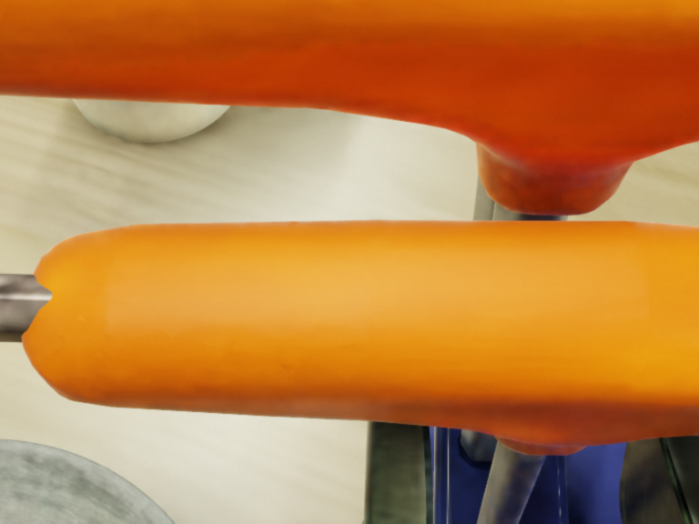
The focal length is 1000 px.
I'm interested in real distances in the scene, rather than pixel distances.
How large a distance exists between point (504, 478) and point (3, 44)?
0.08 meters

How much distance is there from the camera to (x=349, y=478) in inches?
10.83

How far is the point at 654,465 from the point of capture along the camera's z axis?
0.361ft

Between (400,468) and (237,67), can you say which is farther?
(400,468)

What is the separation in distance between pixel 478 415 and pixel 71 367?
1.40 inches

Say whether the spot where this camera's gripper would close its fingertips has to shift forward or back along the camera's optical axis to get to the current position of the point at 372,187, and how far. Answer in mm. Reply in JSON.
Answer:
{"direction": "forward", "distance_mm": 194}

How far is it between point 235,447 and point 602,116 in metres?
0.22

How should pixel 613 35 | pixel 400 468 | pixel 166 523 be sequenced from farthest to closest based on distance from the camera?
pixel 166 523
pixel 400 468
pixel 613 35

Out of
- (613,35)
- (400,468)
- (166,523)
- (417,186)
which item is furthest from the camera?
(417,186)

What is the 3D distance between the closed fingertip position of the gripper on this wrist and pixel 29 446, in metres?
0.14

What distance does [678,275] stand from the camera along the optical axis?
8.1 centimetres

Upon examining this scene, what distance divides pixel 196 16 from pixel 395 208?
0.795ft

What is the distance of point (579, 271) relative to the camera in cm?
8.1

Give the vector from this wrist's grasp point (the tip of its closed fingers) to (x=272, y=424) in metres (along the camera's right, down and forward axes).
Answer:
(-0.044, 0.024, 0.159)

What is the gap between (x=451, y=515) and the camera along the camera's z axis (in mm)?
186

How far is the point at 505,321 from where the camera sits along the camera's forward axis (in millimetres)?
81

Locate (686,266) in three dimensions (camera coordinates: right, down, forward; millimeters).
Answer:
(28, 0, 81)

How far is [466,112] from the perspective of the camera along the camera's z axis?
8.1 centimetres

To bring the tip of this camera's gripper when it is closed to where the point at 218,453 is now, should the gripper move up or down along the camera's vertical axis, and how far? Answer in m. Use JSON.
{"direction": "down", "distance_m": 0.032}

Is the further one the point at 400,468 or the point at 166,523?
the point at 166,523

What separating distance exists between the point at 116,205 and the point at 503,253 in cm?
25.1

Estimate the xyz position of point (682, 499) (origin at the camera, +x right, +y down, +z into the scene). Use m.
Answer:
(0.034, 0.024, 0.101)

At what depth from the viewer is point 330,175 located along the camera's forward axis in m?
0.32

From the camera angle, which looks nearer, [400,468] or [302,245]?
[302,245]

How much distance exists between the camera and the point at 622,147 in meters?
0.08

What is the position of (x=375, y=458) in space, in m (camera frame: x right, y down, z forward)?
(0.003, 0.021, 0.108)

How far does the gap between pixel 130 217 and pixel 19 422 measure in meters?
0.07
